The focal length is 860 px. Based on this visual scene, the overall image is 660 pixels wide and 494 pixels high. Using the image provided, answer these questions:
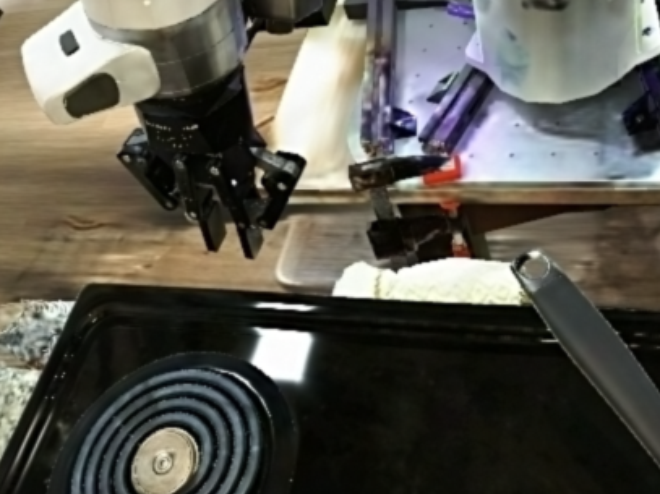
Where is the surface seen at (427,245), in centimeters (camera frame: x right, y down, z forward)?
(11.8, -0.2, 104.5)

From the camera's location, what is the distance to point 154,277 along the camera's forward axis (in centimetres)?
200.3

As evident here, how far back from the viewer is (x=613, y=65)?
807 millimetres

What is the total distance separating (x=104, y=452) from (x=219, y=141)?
26.7cm

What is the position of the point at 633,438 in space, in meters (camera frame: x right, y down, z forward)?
(0.185, 0.117, 0.518)

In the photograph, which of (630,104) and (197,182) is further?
(630,104)

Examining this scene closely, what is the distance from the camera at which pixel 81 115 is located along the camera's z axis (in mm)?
488

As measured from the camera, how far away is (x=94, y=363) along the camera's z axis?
0.68 metres

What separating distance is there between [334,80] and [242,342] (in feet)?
1.51

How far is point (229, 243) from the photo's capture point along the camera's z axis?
1997 mm

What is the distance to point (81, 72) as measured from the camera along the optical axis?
475mm

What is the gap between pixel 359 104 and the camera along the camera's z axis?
96.3 cm

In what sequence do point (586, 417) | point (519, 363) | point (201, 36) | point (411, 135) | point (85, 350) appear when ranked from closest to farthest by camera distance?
point (201, 36)
point (586, 417)
point (519, 363)
point (85, 350)
point (411, 135)

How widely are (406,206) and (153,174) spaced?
0.43 m

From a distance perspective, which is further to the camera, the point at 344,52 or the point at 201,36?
the point at 344,52

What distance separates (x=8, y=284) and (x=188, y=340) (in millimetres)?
1627

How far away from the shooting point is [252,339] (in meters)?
0.65
